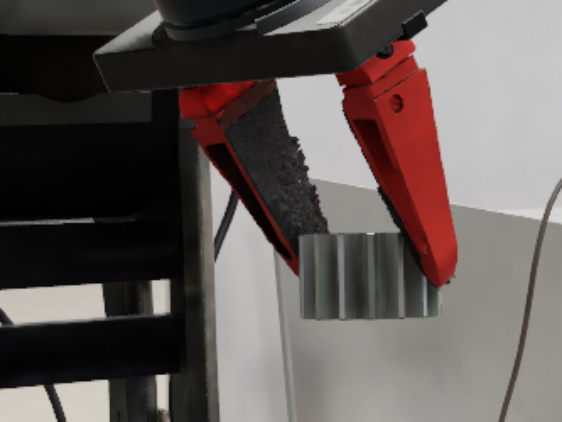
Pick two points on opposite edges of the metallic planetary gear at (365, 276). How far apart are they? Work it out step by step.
True size ≈ 3.8 cm
Edge pixels: (298, 276), (425, 276)
Size in pixels = 425 − 298 = 127 px
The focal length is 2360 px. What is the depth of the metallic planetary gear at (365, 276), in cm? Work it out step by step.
Depth = focal length × true size ÷ size in pixels = 2360 × 3.8 ÷ 127 = 70.6 cm
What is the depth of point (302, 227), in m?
0.718
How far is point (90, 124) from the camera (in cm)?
119.8
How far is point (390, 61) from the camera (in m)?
0.662
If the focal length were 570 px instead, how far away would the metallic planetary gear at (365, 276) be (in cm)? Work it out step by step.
Depth = focal length × true size ÷ size in pixels = 570 × 3.8 ÷ 127 = 17.1 cm
